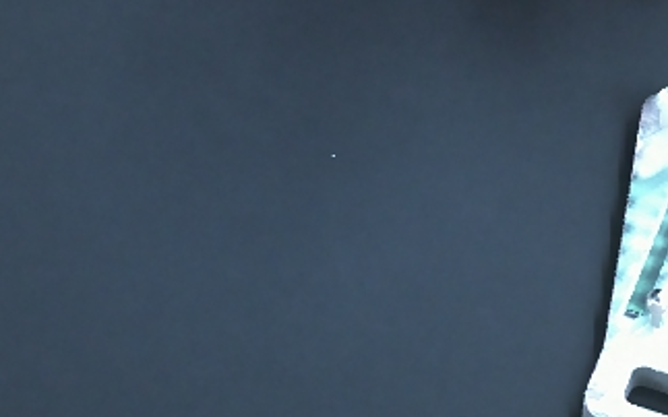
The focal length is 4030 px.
please estimate depth for the point at <92, 139>
Answer in feet. Reply in plain English.

Its depth is about 7.5 ft.

please estimate depth for the point at <460, 242>
Answer in feet. Reply in plain English.

Its depth is about 7.3 ft.

please estimate depth for the point at <435, 236>
Answer in feet. Reply in plain English.

Its depth is about 7.3 ft.

please estimate depth for the point at <152, 17>
Answer in feet. Reply in plain English.

Its depth is about 7.6 ft.

please estimate depth for the point at <437, 190>
Answer in feet. Reply in plain English.

Its depth is about 7.4 ft.

